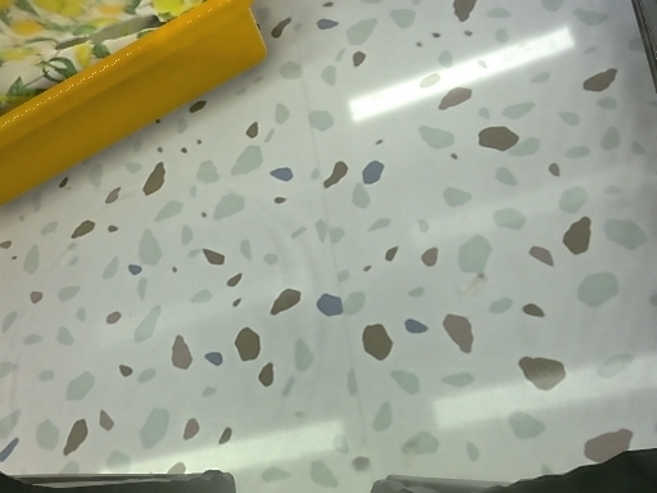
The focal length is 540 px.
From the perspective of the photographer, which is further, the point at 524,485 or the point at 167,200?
the point at 167,200

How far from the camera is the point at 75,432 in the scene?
11.93 inches

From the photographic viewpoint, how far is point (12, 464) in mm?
307

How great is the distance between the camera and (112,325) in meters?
0.324

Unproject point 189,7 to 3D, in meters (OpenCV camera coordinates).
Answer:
(-0.100, -0.173, 0.390)

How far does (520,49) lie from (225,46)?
182mm

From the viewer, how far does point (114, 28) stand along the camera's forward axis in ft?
1.274

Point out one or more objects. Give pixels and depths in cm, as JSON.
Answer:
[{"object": "yellow plastic tray", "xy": [218, 53], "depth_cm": 35.1}]

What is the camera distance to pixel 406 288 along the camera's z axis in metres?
0.279

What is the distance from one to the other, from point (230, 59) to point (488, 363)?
0.251m

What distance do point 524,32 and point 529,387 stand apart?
205mm

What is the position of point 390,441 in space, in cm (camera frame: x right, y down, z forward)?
(2.9, 9.0, 25.2)

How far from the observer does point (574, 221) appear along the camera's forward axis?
266 millimetres

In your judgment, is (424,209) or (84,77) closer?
(424,209)

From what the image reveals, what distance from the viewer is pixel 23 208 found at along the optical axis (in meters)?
0.387

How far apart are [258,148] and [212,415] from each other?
0.164 meters

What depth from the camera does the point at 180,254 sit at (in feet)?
1.081

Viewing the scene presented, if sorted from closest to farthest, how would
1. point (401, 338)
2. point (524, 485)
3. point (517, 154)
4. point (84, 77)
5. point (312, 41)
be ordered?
point (524, 485) < point (401, 338) < point (517, 154) < point (84, 77) < point (312, 41)
